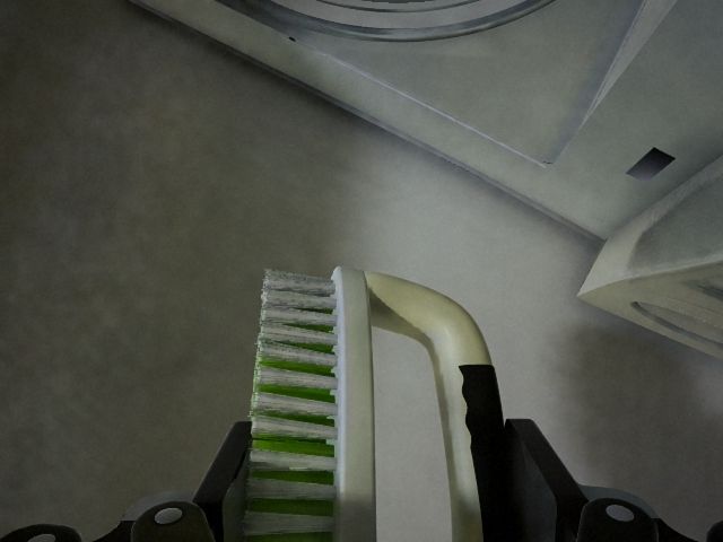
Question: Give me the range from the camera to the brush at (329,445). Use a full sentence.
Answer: The camera sees the brush at (329,445) at a depth of 0.131 meters.

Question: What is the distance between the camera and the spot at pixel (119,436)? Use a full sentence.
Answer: In this image, the depth of the spot at pixel (119,436) is roughly 0.287 meters.

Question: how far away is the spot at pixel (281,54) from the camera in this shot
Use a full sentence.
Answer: The image puts the spot at pixel (281,54) at a depth of 0.306 meters.

